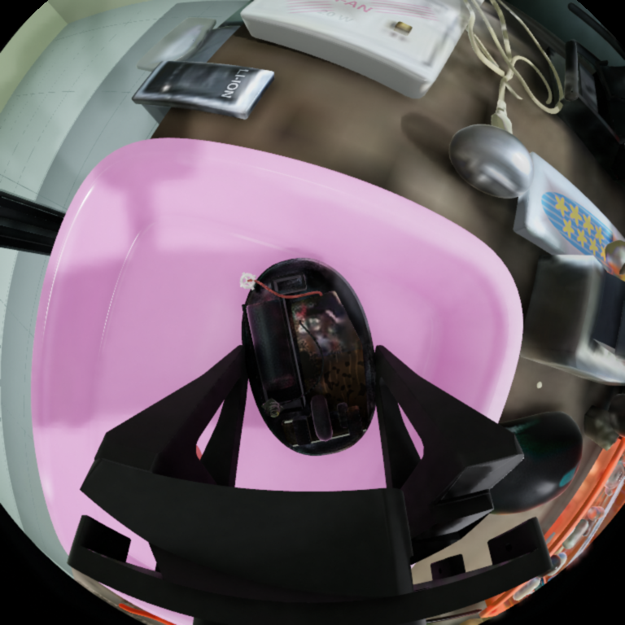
Input: Are the camera and the battery at (181, 89) separated by more than 0.055 m? Format: JSON
Output: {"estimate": true}
Input: Depth to the cream power cord at (500, 119), please. In metres, please. Roughly is fine. Format: JSON
Output: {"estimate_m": 0.12}
Input: What is the Euclidean distance between the black phone rack at (565, 118) and the cream power cord at (500, 119), in metres? Roughly is fine. Format: JSON
Output: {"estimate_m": 0.10}
Input: Please report the distance between the lens and the spot at (241, 266). In metres, please. Roughly is fine. Format: JSON
Output: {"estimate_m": 0.13}
Input: Please determine whether the spot at (267, 182) is closer to the camera than the black phone rack at (565, 118). Format: JSON
Output: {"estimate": true}
Input: Find which of the spot at (261, 516) and the spot at (340, 298) lies farther from the camera. Format: JSON
Output: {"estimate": "spot at (340, 298)"}
Input: closest to cam between the spot at (498, 397) and the spot at (376, 159)? Format: JSON
Output: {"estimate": "spot at (498, 397)"}
Input: At what distance from the camera does the spot at (290, 404) appear, in metres? Roughly is fine. Format: JSON
Output: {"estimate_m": 0.12}
